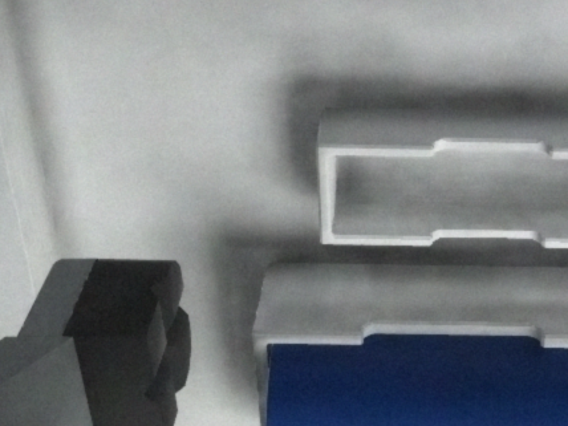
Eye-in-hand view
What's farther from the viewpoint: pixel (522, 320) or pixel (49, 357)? Pixel (522, 320).
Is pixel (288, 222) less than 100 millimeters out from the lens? No.
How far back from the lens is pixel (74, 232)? 204 millimeters.
